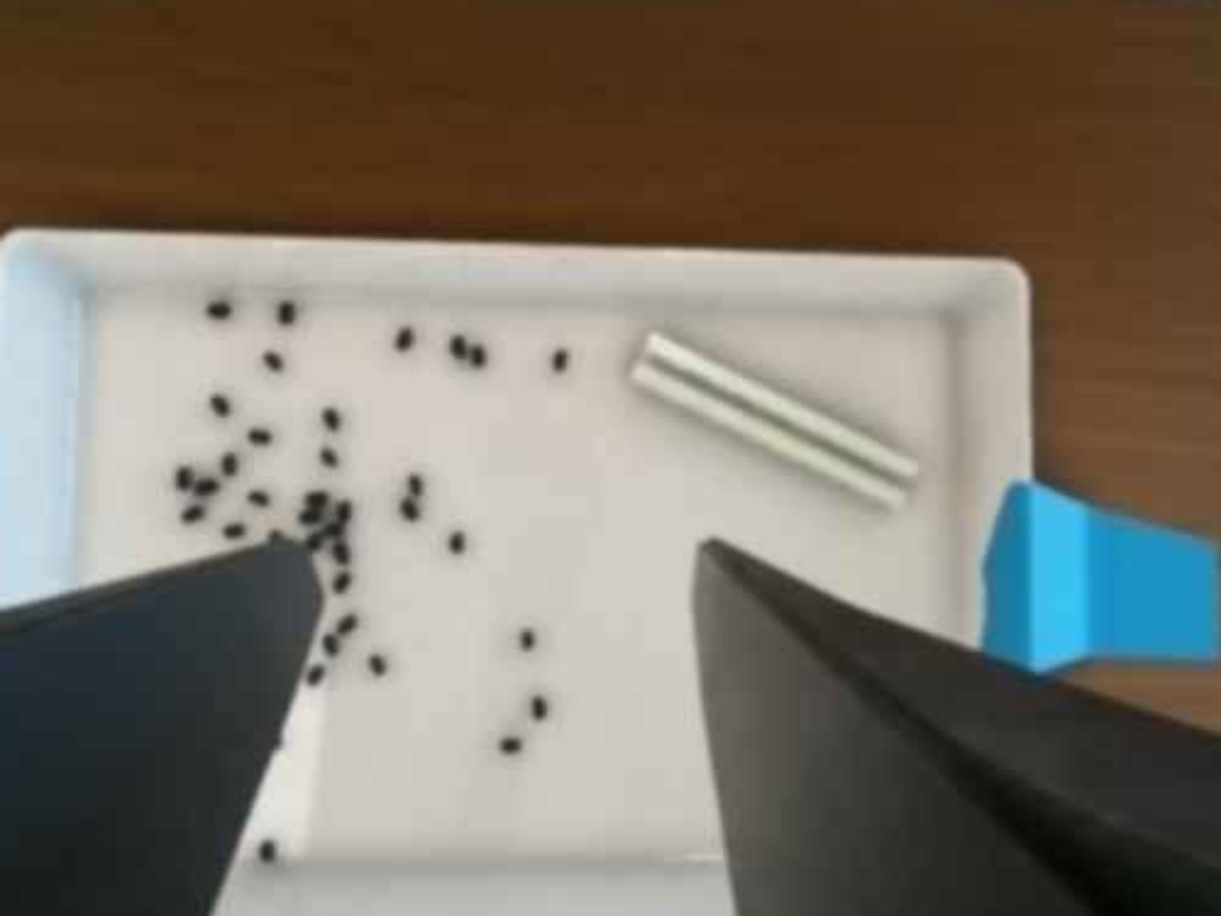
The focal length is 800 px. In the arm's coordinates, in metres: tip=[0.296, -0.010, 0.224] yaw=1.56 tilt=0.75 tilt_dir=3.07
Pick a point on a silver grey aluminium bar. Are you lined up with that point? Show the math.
Silver grey aluminium bar: pixel (702, 396)
Where the gripper would land if it went straight down: (542, 474)
Offset right in the picture ≈ 0.065 m
Offset up in the picture ≈ 0.032 m
Picture right, in the arm's axes = (cos(yaw), sin(yaw)) = (cos(1.56), sin(1.56)) = (0.011, 1.000)
Picture up, in the arm's axes = (-sin(yaw), cos(yaw)) = (-1.000, 0.011)
Move = offset right × picture right + offset up × picture up = 0.065 × (0.011, 1.000) + 0.032 × (-1.000, 0.011) = (-0.031, 0.065) m
Goal = tip + move = (0.296, -0.010) + (-0.031, 0.065) = (0.265, 0.055) m
Distance to move = √((-0.031)² + 0.065²) = 0.072 m
Lined up (within 0.02 m)? 0.072 ≥ 0.02, so no
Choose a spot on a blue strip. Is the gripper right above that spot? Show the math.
Blue strip: pixel (1139, 594)
Where the gripper would land if it went straight down: (542, 474)
Offset right in the picture ≈ 0.262 m
Offset up in the picture ≈ -0.052 m
Picture right, in the arm's axes = (cos(yaw), sin(yaw)) = (cos(1.56), sin(1.56)) = (0.011, 1.000)
Picture up, in the arm's axes = (-sin(yaw), cos(yaw)) = (-1.000, 0.011)
Move = offset right × picture right + offset up × picture up = 0.262 × (0.011, 1.000) + (-0.052) × (-1.000, 0.011) = (0.055, 0.261) m
Goal = tip + move = (0.296, -0.010) + (0.055, 0.261) = (0.351, 0.251) m
Distance to move = √(0.055² + 0.261²) = 0.267 m
Lined up (within 0.02 m)? 0.267 ≥ 0.02, so no
